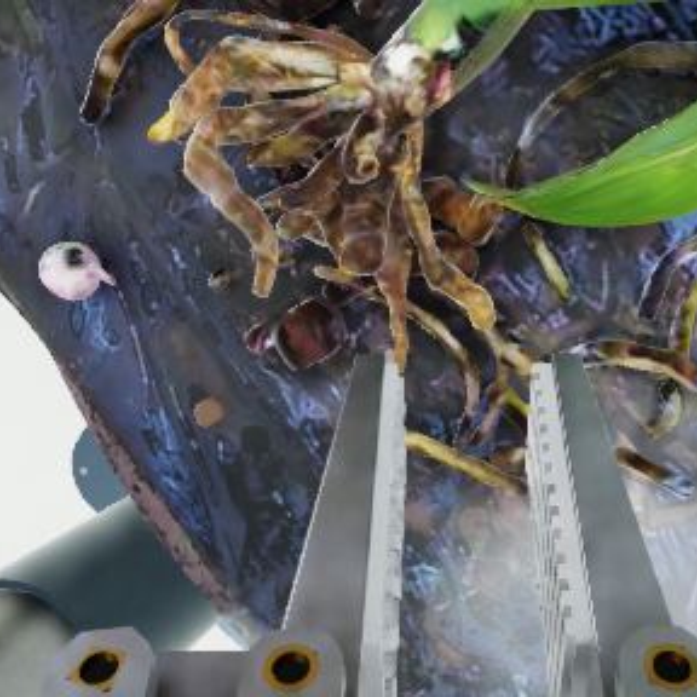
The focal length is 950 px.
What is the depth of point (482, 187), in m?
0.293
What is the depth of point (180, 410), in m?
0.357
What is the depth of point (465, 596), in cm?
34.1
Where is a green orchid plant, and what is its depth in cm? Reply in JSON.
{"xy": [371, 223], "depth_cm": 28.1}
